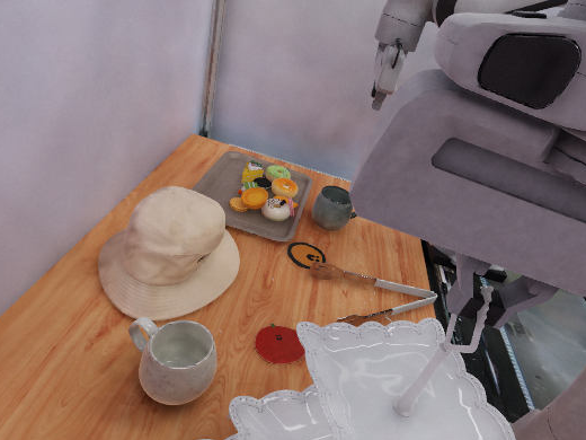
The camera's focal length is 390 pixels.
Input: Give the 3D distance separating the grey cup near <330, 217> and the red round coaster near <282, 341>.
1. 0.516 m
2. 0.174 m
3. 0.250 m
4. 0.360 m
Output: 4
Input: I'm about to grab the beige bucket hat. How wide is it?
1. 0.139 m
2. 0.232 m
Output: 2
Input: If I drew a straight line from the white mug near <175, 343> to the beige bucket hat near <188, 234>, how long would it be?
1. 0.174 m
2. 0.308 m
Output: 1
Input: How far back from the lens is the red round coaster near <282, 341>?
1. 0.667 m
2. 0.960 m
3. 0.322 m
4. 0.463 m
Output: 1
